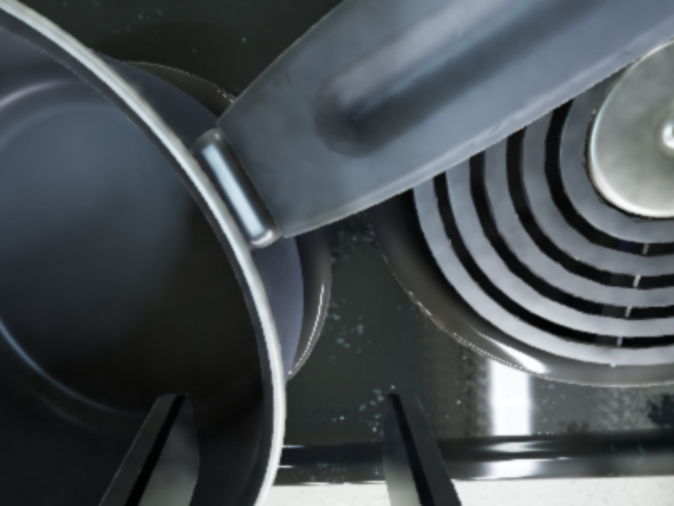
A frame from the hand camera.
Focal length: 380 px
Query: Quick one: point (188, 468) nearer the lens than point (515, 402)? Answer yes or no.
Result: yes
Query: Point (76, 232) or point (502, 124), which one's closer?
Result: point (502, 124)
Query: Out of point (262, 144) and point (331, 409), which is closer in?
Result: point (262, 144)
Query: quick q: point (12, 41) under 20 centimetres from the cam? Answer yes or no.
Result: yes
